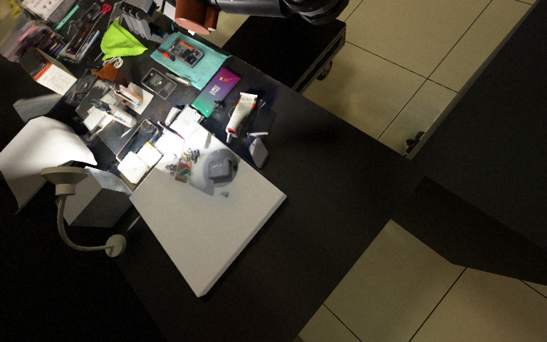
i need the depth for the large white slab at 214,229

595 millimeters

Does the camera see the green cloth at 112,40 from a shorter distance than the small white box at 131,164? (Y/N)

N

If I'm looking through this camera, how far away is the spot at pixel 261,255?

585 millimeters

The white orange tube at 237,122 and the green purple package at 207,96: distance?

169 millimeters

What distance is the white orange tube at 237,122 from the camera at?

674 millimeters

Is it the spot at pixel 367,234 or the green purple package at 207,96 that's farther from the camera?

The green purple package at 207,96

Report the depth value at the spot at pixel 230,175.

612 millimeters

